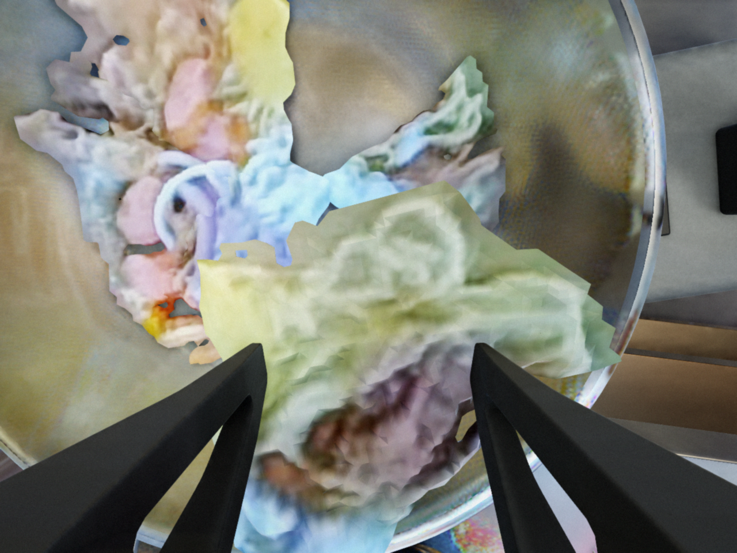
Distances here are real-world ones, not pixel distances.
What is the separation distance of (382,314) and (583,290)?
0.052 metres

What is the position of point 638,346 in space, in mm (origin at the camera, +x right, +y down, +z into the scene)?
(583, 151, 859)

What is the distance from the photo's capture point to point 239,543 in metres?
0.118

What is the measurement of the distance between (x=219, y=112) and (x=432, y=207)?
19.3 centimetres

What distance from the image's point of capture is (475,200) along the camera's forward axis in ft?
0.723

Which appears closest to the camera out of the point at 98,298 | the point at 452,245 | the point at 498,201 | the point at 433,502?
the point at 452,245

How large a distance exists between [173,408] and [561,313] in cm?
8.5

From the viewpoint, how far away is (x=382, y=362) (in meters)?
0.111

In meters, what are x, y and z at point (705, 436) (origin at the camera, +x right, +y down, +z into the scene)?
(0.237, 0.112, 0.280)

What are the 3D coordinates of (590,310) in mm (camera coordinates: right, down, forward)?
(52, 8, 93)

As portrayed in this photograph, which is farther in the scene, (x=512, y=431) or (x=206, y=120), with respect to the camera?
(x=206, y=120)

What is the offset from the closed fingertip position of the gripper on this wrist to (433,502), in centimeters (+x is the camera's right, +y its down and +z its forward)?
(3.2, 8.5, 7.6)

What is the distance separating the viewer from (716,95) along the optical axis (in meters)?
0.723

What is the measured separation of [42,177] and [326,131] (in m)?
0.162

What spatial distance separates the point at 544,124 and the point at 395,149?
7.6cm

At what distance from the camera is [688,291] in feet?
2.566

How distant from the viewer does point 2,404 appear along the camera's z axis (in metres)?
0.201

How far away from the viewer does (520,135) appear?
0.203m

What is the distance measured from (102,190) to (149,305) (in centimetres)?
7.4

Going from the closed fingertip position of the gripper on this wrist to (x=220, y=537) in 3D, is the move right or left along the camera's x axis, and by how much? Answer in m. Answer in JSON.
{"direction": "left", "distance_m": 0.032}

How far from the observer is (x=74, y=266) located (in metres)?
0.238

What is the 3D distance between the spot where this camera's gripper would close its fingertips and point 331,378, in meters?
0.013

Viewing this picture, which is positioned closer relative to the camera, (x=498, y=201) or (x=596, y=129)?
(x=596, y=129)

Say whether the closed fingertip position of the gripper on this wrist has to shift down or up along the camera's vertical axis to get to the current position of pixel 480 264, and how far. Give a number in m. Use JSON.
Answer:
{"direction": "up", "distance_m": 0.027}

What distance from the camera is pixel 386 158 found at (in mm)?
226

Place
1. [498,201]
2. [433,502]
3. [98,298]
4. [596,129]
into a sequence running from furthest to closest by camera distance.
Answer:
[98,298] → [498,201] → [433,502] → [596,129]
